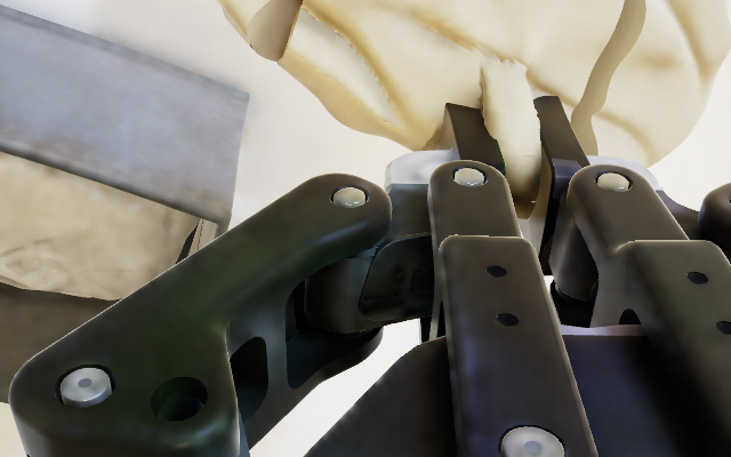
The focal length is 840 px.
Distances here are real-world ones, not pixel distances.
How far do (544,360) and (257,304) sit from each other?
3.6cm

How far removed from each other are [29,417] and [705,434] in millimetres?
68

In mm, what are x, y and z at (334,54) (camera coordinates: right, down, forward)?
(-6, -33, 158)

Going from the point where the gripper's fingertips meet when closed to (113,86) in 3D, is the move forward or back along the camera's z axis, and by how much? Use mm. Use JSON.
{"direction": "forward", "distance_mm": 241}

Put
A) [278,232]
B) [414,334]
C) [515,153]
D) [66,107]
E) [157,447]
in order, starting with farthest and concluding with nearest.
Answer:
[414,334], [66,107], [515,153], [278,232], [157,447]

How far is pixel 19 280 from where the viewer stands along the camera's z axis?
1.500 feet

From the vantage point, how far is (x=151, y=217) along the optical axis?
46.6cm

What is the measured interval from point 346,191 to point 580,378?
4.4 centimetres

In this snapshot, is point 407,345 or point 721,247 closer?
point 721,247

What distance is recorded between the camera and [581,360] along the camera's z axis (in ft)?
0.314

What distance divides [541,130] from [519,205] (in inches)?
0.53

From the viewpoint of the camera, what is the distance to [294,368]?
0.123 metres

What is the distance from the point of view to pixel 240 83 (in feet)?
1.535

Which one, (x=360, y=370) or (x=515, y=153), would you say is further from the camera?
(x=360, y=370)

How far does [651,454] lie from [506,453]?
19mm

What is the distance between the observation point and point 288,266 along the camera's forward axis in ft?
0.350

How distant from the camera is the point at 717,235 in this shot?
0.398ft

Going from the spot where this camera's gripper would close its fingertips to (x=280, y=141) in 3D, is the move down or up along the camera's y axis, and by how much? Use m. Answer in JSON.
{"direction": "up", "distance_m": 0.030}

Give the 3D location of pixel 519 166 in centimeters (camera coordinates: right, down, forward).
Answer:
(2.6, -1.0, 13.9)

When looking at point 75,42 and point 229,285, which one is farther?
point 75,42

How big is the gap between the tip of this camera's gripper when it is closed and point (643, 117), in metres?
0.033

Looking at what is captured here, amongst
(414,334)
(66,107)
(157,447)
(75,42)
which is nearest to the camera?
(157,447)

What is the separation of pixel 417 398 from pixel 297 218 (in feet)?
0.115

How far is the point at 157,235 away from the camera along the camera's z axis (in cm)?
47.2

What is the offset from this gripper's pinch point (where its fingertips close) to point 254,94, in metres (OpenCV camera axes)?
(-0.088, -0.055, 0.301)

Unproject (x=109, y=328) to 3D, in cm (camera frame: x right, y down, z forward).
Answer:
(-2.9, 1.1, 9.4)

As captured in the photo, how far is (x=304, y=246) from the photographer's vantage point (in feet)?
0.360
